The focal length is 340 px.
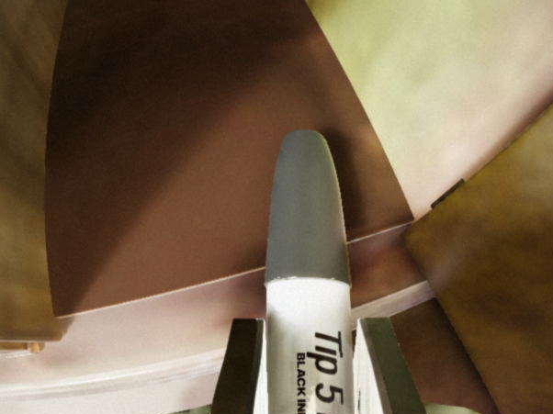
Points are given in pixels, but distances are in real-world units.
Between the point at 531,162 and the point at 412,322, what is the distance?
88 mm

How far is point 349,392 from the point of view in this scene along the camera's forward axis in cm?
6.9

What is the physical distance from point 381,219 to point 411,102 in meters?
0.048

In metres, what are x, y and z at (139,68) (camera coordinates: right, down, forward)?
(-0.071, -0.070, 0.157)

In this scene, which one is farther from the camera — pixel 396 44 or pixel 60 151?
pixel 60 151

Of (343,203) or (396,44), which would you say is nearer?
(396,44)

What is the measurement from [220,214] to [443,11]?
0.346ft

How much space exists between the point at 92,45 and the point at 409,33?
167mm

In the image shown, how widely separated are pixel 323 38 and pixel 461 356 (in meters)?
0.171

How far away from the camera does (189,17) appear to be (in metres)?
0.172

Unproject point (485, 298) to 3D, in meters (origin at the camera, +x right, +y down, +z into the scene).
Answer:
(0.069, 0.031, 0.098)

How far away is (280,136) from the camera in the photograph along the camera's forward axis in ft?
0.477

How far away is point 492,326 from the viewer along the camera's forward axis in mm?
99

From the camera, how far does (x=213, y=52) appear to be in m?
0.162

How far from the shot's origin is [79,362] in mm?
112

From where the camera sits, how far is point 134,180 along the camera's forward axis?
5.33 inches

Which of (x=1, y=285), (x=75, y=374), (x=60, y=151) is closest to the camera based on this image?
(x=1, y=285)

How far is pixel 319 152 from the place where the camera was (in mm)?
100

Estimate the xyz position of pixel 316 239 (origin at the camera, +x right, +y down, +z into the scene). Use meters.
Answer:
(0.010, 0.008, 0.084)

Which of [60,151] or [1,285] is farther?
[60,151]

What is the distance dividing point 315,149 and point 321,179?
11 millimetres

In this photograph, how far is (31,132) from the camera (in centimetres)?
12.7

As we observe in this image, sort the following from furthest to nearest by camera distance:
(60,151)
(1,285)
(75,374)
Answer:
(60,151), (75,374), (1,285)
